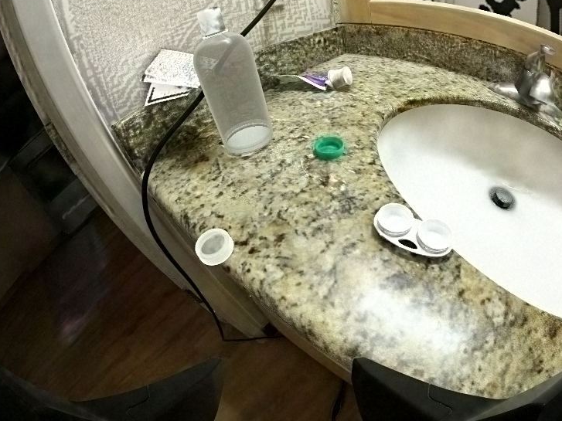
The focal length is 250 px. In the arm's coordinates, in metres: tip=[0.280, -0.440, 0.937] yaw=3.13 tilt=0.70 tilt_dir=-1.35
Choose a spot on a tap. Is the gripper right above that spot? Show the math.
Tap: at (532, 95)
Going straight down, the gripper lands at: (332, 391)
Gap right in the image ≈ 0.336 m
Gap up in the image ≈ 0.231 m
Image right, in the arm's axes = (cos(yaw), sin(yaw)) = (cos(3.13), sin(3.13)) = (-1.000, 0.012)
Image up, in the arm's axes = (-sin(yaw), cos(yaw)) = (-0.012, -1.000)
Move = gap right × image right + gap up × image up = 0.336 × (-1.000, 0.012) + 0.231 × (-0.012, -1.000) = (-0.339, -0.227) m
New position = tip + move = (0.280, -0.440) + (-0.339, -0.227) = (-0.059, -0.667) m
Length of the move = √((-0.339)² + (-0.227)²) = 0.408 m
Lined up (within 0.02 m)? 0.408 ≥ 0.02, so no
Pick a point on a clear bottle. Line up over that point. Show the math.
Clear bottle: at (222, 62)
Going straight down, the gripper lands at: (332, 391)
Gap right in the image ≈ -0.052 m
Gap up in the image ≈ 0.227 m
Image right, in the arm's axes = (cos(yaw), sin(yaw)) = (cos(3.13), sin(3.13)) = (-1.000, 0.012)
Image up, in the arm's axes = (-sin(yaw), cos(yaw)) = (-0.012, -1.000)
Move = gap right × image right + gap up × image up = -0.052 × (-1.000, 0.012) + 0.227 × (-0.012, -1.000) = (0.049, -0.228) m
New position = tip + move = (0.280, -0.440) + (0.049, -0.228) = (0.329, -0.668) m
Length of the move = √(0.049² + (-0.228)²) = 0.233 m
Lined up already (within 0.02 m)? 0.233 ≥ 0.02, so no
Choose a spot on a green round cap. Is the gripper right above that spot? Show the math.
Green round cap: at (318, 146)
Going straight down, the gripper lands at: (332, 391)
Gap right in the image ≈ 0.026 m, ignoring height (the point only appears left of the landing spot because of the viewpoint)
Gap up in the image ≈ 0.215 m
Image right, in the arm's axes = (cos(yaw), sin(yaw)) = (cos(3.13), sin(3.13)) = (-1.000, 0.012)
Image up, in the arm's axes = (-sin(yaw), cos(yaw)) = (-0.012, -1.000)
Move = gap right × image right + gap up × image up = 0.026 × (-1.000, 0.012) + 0.215 × (-0.012, -1.000) = (-0.029, -0.215) m
New position = tip + move = (0.280, -0.440) + (-0.029, -0.215) = (0.251, -0.655) m
Length of the move = √((-0.029)² + (-0.215)²) = 0.217 m
Lined up (within 0.02 m)? 0.217 ≥ 0.02, so no
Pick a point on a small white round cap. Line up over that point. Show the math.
Small white round cap: at (216, 250)
Going straight down, the gripper lands at: (332, 391)
Gap right in the image ≈ -0.064 m
Gap up in the image ≈ 0.093 m
Image right, in the arm's axes = (cos(yaw), sin(yaw)) = (cos(3.13), sin(3.13)) = (-1.000, 0.012)
Image up, in the arm's axes = (-sin(yaw), cos(yaw)) = (-0.012, -1.000)
Move = gap right × image right + gap up × image up = -0.064 × (-1.000, 0.012) + 0.093 × (-0.012, -1.000) = (0.063, -0.094) m
New position = tip + move = (0.280, -0.440) + (0.063, -0.094) = (0.343, -0.534) m
Length of the move = √(0.063² + (-0.094)²) = 0.113 m
Lined up already (within 0.02 m)? 0.113 ≥ 0.02, so no
